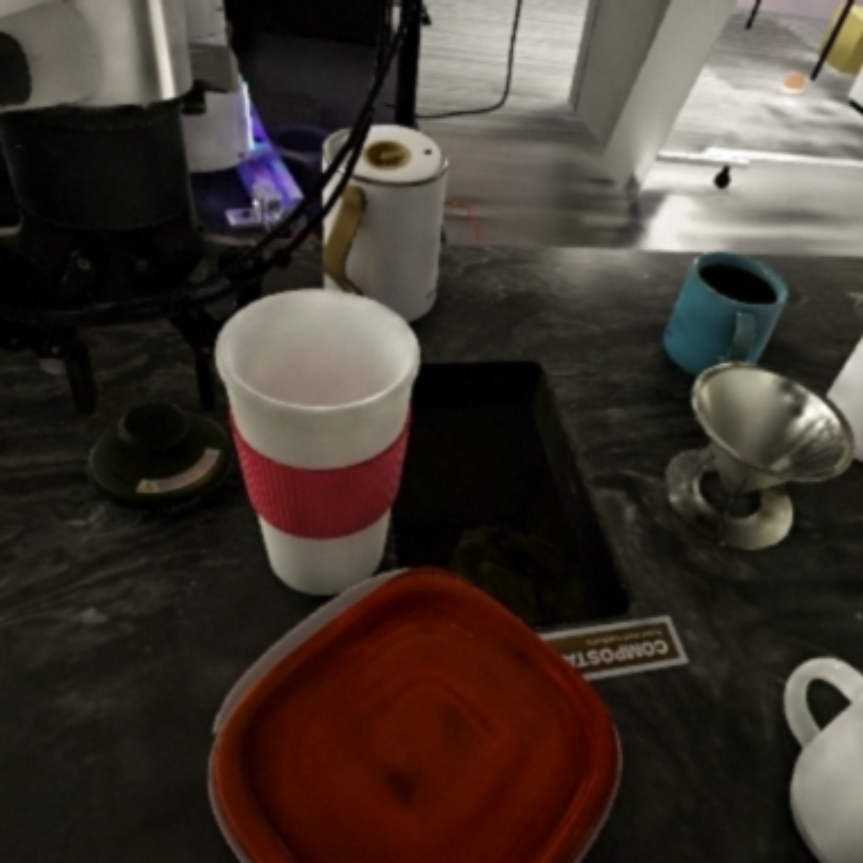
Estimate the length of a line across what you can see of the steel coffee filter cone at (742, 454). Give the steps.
Real size ~ 13.1 cm
Opposite edges: (682, 519), (808, 384)
Size in the image = sqrt((808 - 682)**2 + (519 - 384)**2) = 185 px
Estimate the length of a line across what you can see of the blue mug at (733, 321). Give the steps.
Real size ~ 8.2 cm
Opposite edges: (679, 297), (769, 337)
Size in the image = sqrt((769 - 679)**2 + (337 - 297)**2) = 98 px
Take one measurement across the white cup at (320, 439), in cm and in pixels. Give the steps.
Real size ~ 8.2 cm
Opposite edges: (240, 459), (410, 418)
Size in the image = sqrt((410 - 240)**2 + (459 - 418)**2) = 175 px
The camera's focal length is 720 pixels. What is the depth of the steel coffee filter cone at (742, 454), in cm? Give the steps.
Distance = focal length * real size / size in the image = 720 * 13.1 / 185 = 51.0 cm
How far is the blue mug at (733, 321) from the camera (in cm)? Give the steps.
Distance = focal length * real size / size in the image = 720 * 8.2 / 98 = 60.2 cm
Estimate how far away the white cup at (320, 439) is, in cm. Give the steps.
Distance = focal length * real size / size in the image = 720 * 8.2 / 175 = 33.7 cm
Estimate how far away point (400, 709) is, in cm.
33.1
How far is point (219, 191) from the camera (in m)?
0.913
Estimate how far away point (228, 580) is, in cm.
41.6
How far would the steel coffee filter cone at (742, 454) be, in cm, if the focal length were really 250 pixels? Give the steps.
Distance = focal length * real size / size in the image = 250 * 13.1 / 185 = 17.7 cm
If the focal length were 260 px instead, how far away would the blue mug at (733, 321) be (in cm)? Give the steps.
Distance = focal length * real size / size in the image = 260 * 8.2 / 98 = 21.8 cm
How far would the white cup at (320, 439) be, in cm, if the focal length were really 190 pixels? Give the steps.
Distance = focal length * real size / size in the image = 190 * 8.2 / 175 = 8.9 cm
